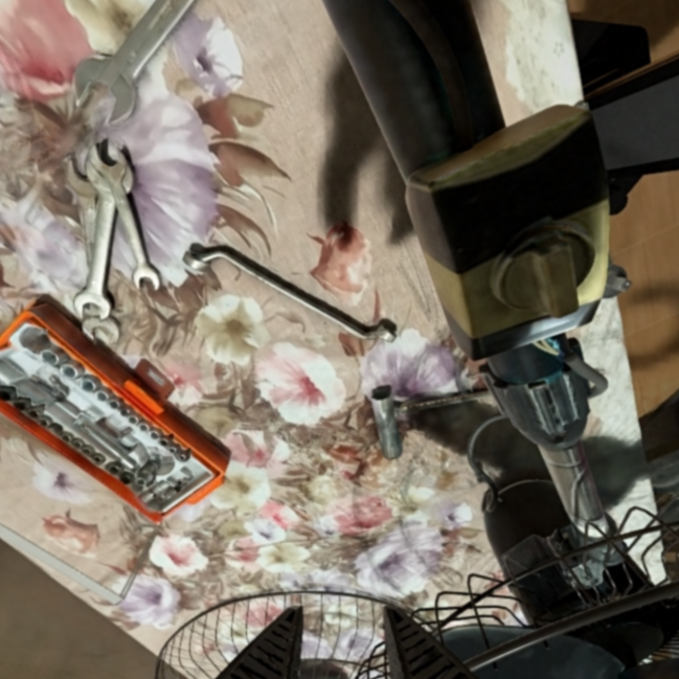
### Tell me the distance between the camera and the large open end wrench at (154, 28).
23.1 cm

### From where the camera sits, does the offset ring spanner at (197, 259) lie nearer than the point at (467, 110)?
No

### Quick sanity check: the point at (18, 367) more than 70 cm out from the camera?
No

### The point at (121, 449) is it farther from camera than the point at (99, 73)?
Yes

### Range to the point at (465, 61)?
9.2 cm

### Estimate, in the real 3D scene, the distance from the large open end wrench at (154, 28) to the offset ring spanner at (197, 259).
16.2 cm

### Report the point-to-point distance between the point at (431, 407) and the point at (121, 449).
34.0 cm

